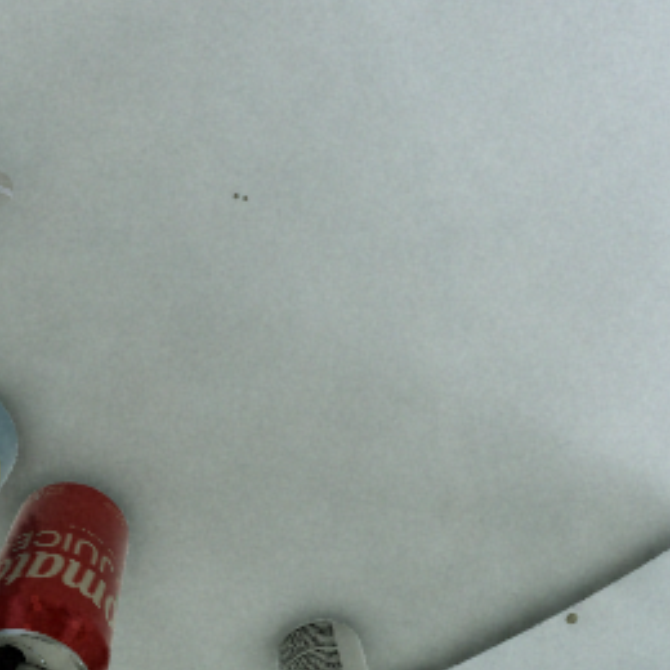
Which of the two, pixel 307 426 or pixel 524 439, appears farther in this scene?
pixel 524 439

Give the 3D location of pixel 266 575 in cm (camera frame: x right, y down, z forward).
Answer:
(-3.9, 14.1, 34.1)

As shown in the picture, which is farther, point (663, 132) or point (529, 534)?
point (529, 534)

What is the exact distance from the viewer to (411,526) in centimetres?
35.0

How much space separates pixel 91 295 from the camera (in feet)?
0.933

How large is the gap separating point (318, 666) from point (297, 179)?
0.260m

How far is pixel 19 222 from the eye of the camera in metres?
0.269

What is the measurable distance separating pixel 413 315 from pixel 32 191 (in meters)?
0.197

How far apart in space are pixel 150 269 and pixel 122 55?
106 millimetres

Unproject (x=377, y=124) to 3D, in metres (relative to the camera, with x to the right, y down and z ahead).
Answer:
(0.023, -0.103, 0.291)

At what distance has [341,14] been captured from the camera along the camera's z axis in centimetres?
27.5

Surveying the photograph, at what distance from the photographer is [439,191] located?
1.001 feet

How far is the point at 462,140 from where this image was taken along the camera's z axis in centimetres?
30.1

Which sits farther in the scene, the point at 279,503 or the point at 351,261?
the point at 279,503

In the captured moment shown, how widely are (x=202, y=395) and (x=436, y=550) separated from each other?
172mm

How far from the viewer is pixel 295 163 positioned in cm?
28.9

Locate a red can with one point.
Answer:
(76,568)

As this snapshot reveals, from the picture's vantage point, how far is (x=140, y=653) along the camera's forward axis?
340 mm
